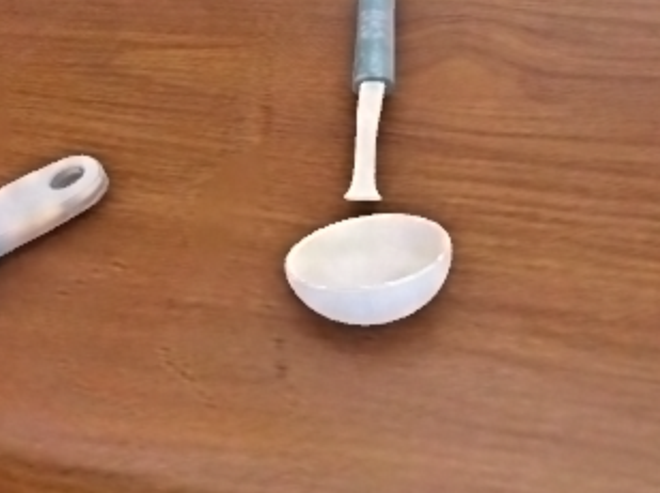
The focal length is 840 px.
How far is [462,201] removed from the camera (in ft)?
0.878

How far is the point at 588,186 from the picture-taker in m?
0.267

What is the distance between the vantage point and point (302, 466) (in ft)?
0.745

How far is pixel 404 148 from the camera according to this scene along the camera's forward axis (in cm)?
28.1

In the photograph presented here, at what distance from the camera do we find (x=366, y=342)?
24.5 centimetres

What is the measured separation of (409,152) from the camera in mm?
280

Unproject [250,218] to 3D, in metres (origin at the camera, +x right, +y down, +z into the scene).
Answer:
(-0.026, -0.010, 0.271)

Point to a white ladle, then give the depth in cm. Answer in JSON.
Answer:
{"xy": [387, 263], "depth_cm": 25.4}

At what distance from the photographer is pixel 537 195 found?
0.875 ft

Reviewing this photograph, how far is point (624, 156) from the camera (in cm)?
27.2
